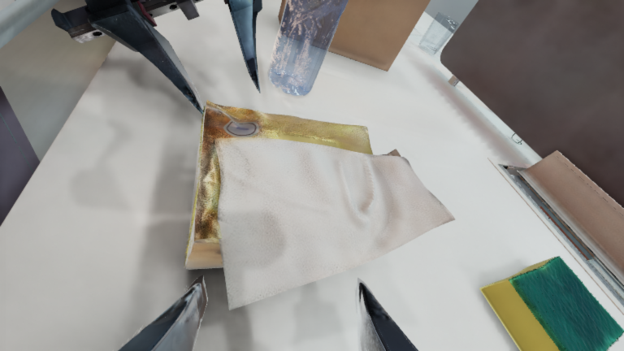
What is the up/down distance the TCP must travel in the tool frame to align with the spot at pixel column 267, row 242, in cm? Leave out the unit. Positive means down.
-1.2
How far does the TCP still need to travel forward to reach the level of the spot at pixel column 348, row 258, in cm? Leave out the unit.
2.8
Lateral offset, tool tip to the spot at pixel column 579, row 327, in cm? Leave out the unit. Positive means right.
23.0
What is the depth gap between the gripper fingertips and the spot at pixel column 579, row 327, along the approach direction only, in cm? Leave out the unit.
5.1
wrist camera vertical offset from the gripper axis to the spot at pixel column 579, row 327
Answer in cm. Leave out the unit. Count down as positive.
9.7
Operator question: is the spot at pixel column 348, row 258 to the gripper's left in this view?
no
